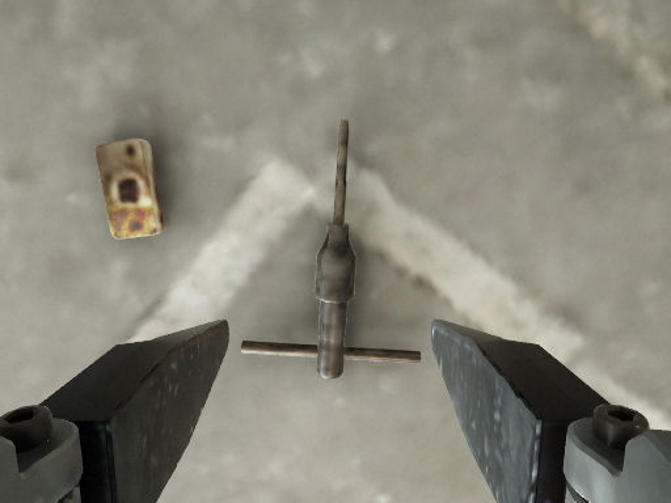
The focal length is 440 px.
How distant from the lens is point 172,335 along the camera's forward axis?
0.09 m

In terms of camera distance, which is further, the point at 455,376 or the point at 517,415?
the point at 455,376

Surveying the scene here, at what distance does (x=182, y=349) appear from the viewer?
80 mm

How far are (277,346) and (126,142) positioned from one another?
0.10 m

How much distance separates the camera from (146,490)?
65 mm

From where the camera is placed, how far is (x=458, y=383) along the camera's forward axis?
90 mm

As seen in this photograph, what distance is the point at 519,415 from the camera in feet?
0.20

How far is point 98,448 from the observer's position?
0.06 meters

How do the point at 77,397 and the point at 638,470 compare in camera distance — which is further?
the point at 77,397

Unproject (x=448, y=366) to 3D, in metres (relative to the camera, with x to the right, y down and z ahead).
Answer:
(0.025, 0.025, 0.098)

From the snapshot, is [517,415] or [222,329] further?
[222,329]

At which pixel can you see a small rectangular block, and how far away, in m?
[142, 218], 0.182 m

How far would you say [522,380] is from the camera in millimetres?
65

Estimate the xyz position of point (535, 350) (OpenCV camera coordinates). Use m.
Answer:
(0.035, 0.017, 0.077)

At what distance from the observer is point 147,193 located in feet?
0.59

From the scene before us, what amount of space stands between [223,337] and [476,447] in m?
0.06
